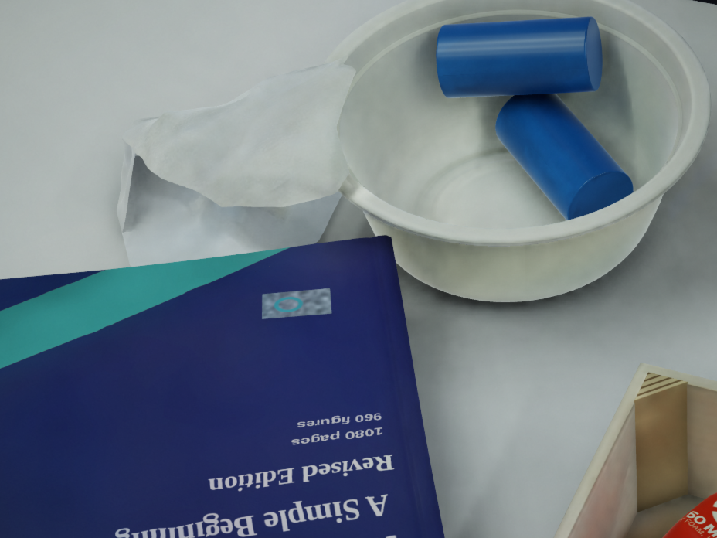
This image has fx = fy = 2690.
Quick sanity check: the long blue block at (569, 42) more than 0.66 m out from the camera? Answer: Yes
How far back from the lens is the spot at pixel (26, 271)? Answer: Around 1.067 m
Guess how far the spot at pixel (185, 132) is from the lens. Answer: Around 1.020 m
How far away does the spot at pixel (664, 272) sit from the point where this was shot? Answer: Around 1.036 m
